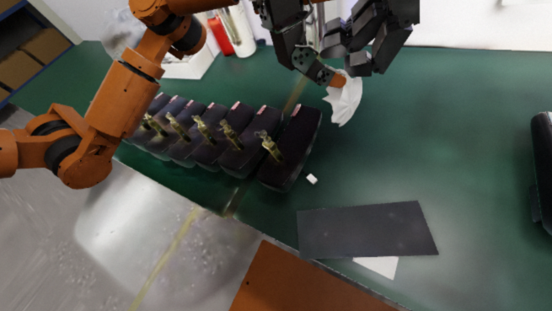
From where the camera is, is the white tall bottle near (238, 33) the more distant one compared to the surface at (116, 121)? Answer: yes
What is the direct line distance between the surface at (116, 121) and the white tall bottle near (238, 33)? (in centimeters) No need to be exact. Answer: 47
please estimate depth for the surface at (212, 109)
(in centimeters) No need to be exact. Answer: 56
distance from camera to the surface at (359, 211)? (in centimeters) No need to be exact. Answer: 38
